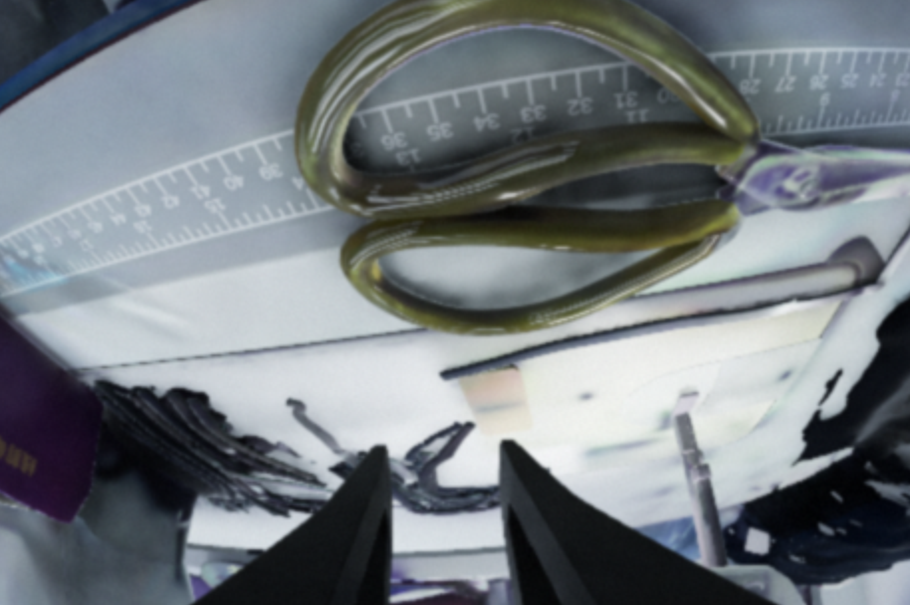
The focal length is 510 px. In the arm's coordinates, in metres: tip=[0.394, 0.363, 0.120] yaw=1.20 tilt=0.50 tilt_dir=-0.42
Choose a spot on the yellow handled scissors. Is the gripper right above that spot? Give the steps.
Yellow handled scissors: pixel (685, 237)
Spot straight below the gripper: (440, 283)
Gap right in the image ≈ 0.060 m
Gap up in the image ≈ 0.031 m
Image right, in the arm's axes = (cos(yaw), sin(yaw)) = (cos(1.20), sin(1.20)) = (0.362, 0.932)
Image up, in the arm's axes = (-sin(yaw), cos(yaw)) = (-0.932, 0.362)
Move = gap right × image right + gap up × image up = 0.060 × (0.362, 0.932) + 0.031 × (-0.932, 0.362) = (-0.007, 0.067) m
New position = tip + move = (0.394, 0.363) + (-0.007, 0.067) = (0.387, 0.430) m
Length of the move = √((-0.007)² + 0.067²) = 0.067 m
Lined up (within 0.02 m)? 0.067 ≥ 0.02, so no
